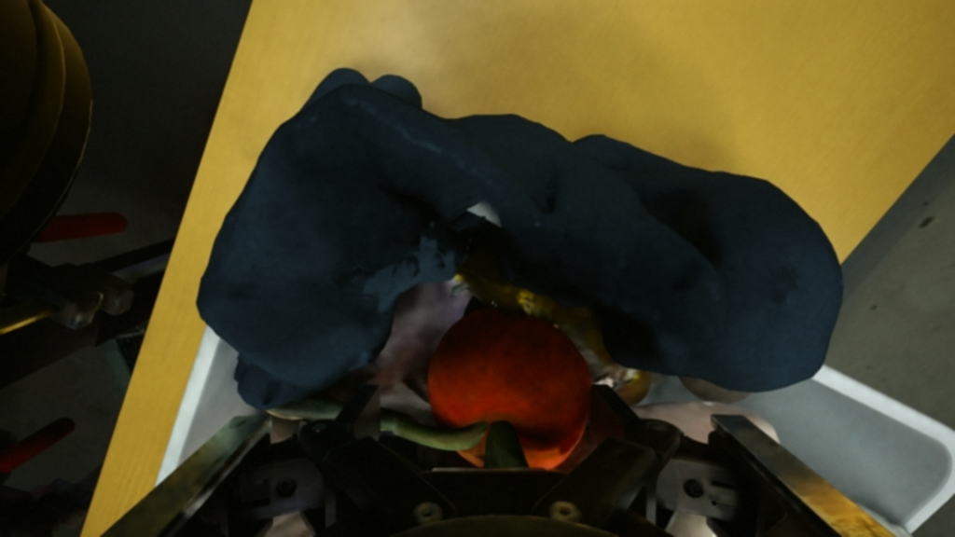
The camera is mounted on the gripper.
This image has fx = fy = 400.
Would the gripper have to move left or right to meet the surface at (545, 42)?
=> Right
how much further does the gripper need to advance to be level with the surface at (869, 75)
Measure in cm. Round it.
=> 10 cm
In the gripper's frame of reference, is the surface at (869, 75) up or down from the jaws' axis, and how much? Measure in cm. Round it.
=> Up: 18 cm
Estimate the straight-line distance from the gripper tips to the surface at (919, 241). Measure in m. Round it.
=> 0.32 m
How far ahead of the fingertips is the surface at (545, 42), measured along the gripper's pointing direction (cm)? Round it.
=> 10 cm
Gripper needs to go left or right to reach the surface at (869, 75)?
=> Right
